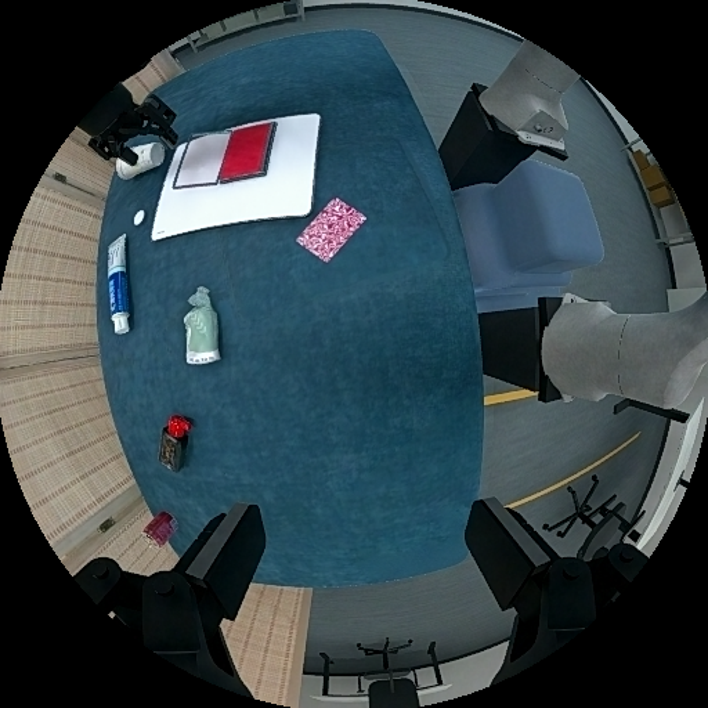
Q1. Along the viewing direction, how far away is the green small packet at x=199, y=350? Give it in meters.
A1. 0.290 meters

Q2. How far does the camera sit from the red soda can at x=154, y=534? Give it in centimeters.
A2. 27.2 centimeters

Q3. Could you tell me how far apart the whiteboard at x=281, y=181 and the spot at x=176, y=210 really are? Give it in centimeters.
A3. 19.0 centimeters

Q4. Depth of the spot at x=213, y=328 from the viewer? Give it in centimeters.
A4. 30.0 centimeters

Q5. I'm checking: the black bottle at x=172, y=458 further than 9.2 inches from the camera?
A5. yep

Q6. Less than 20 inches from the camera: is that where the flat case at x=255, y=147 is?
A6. yep

